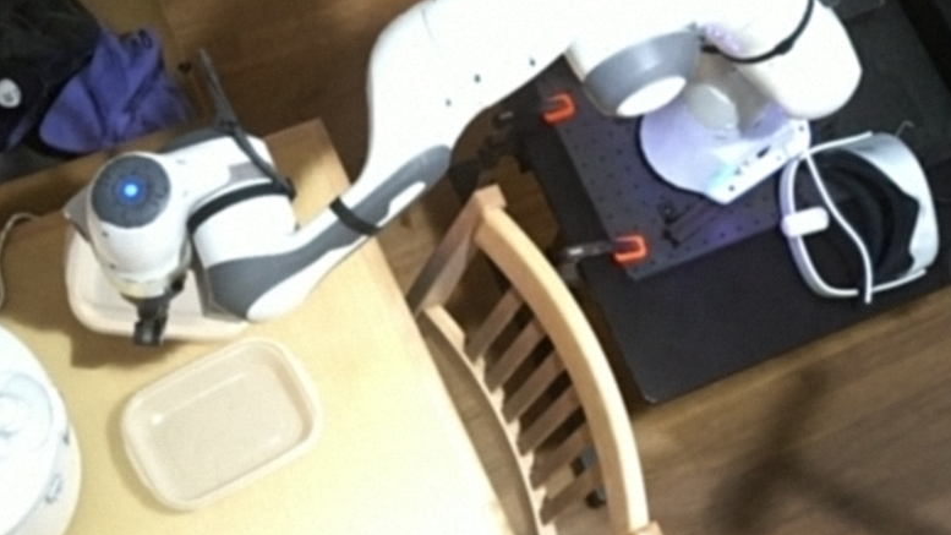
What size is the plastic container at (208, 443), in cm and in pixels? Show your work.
True size ≈ 21.3 cm
Opposite edges: (133, 465), (309, 377)
Apparent size = √((309 − 133)² + (465 − 377)²) = 197 px
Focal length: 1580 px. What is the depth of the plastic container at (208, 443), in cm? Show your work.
Distance = focal length × true size / apparent size = 1580 × 21.3 / 197 = 170.8 cm
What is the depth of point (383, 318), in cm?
188.7
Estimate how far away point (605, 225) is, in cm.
200.3
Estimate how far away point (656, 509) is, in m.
2.67
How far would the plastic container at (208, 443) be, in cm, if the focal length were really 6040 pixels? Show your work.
Distance = focal length × true size / apparent size = 6040 × 21.3 / 197 = 653.1 cm
